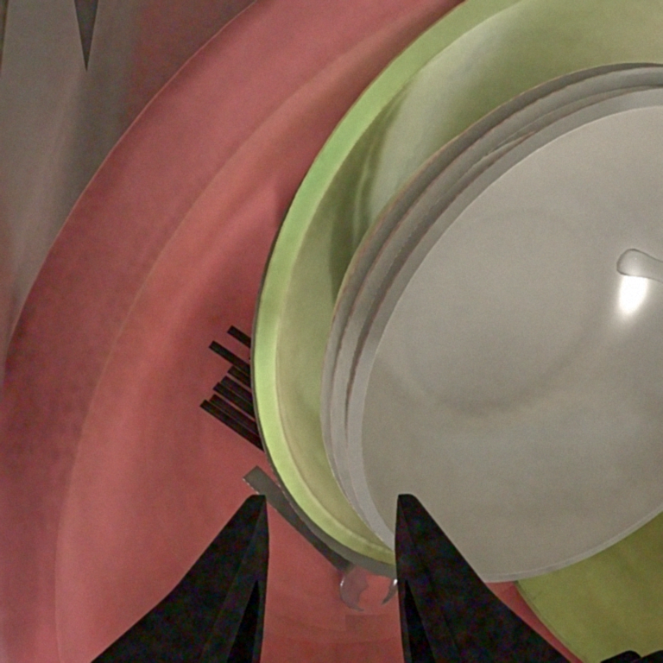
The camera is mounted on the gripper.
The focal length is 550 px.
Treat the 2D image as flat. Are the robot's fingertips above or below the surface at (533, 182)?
below
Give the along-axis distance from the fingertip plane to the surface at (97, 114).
approx. 4.7 inches
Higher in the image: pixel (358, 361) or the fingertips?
pixel (358, 361)
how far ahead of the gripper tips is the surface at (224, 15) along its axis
approx. 6.1 inches
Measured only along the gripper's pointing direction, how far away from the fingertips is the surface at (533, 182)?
approx. 3.9 inches
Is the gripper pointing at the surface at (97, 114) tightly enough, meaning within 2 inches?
nope
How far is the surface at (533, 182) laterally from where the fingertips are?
right 2.5 inches
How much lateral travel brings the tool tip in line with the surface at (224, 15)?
left 1.6 inches
